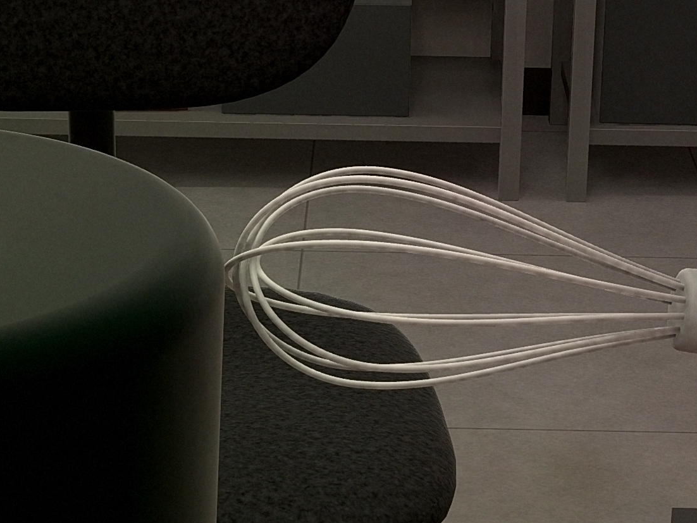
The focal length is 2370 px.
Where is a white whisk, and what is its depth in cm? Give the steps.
Location: (691, 290)
Endpoints: (468, 189), (482, 376)
Span in the image = √((482 - 468)² + (376 - 189)²) = 188 px
Real span ≈ 4.6 cm
Distance = focal length × real span / span in the image = 2370 × 4.6 / 188 = 58.0 cm
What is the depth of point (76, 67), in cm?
173.1
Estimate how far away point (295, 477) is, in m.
1.46
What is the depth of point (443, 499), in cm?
148.2
